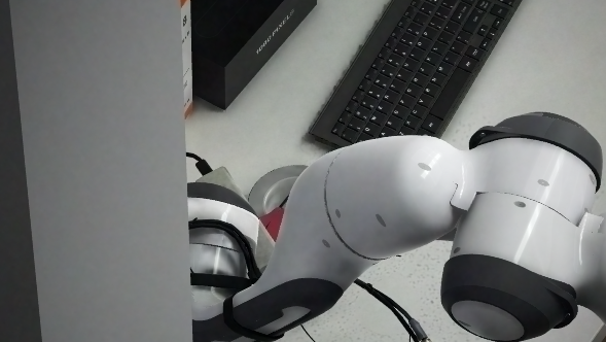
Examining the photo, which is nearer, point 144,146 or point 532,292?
point 144,146

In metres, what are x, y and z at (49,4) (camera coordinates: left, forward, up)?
(0.112, 1.237, 0.074)

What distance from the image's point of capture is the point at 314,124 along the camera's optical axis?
325.0 cm

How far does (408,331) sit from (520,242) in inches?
15.61

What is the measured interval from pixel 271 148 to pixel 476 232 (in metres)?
0.800

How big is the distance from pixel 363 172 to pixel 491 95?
0.807 metres

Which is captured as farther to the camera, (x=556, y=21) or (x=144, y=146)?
(x=556, y=21)

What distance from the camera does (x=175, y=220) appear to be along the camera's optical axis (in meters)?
1.485

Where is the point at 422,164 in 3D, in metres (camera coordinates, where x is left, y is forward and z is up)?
(-0.106, 2.497, 0.006)

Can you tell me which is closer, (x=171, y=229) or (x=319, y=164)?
(x=171, y=229)

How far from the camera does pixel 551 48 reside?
3354 millimetres

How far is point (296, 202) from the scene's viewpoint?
2.595 m

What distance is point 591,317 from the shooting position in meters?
3.110

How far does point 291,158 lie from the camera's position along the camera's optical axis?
324.3 cm

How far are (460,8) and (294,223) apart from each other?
0.841 metres

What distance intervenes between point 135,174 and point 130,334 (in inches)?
4.99

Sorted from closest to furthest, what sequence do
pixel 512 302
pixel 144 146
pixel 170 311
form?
pixel 144 146 < pixel 170 311 < pixel 512 302

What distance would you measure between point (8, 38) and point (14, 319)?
0.223 meters

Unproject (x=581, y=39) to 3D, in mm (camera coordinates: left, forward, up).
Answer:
(-335, 3364, 158)

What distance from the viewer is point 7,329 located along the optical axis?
4.635 ft

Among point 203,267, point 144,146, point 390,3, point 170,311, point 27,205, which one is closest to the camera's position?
point 27,205

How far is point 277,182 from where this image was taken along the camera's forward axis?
10.364ft

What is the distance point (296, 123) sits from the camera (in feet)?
10.748
